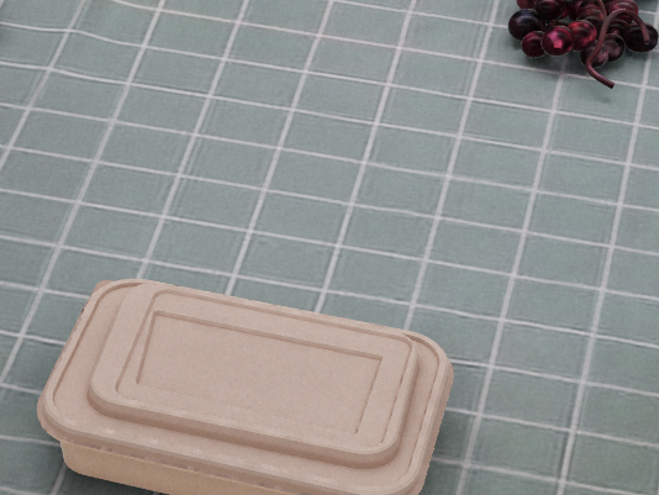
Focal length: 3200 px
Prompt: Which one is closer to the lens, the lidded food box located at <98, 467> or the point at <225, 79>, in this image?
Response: lidded food box located at <98, 467>

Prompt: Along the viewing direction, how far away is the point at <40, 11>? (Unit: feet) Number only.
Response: 6.1

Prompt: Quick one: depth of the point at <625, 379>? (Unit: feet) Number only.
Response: 5.4

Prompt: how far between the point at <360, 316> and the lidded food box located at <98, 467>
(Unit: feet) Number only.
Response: 0.6

